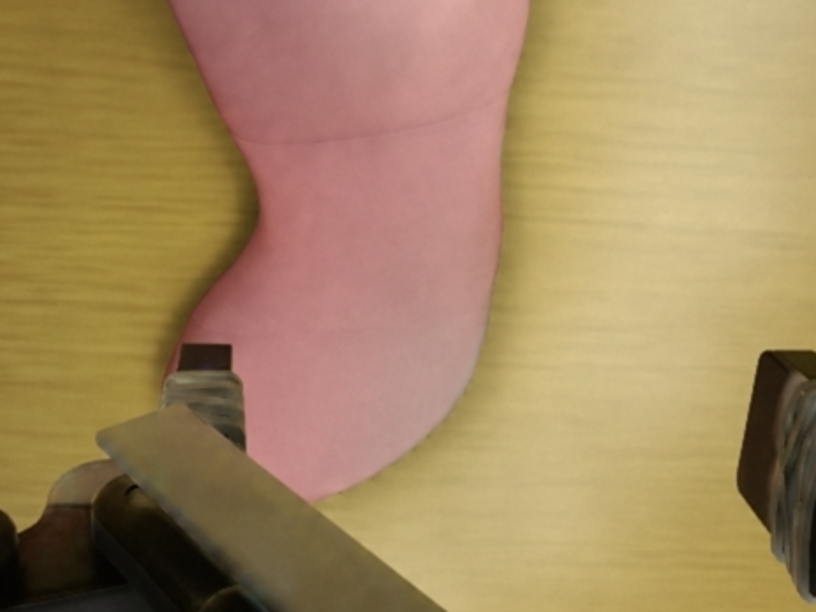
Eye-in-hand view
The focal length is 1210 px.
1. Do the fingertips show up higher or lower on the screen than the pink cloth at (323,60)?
lower
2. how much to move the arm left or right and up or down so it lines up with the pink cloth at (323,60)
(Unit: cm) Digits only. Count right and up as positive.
-1.7, 3.1
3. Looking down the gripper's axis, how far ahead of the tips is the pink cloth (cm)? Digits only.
8.8
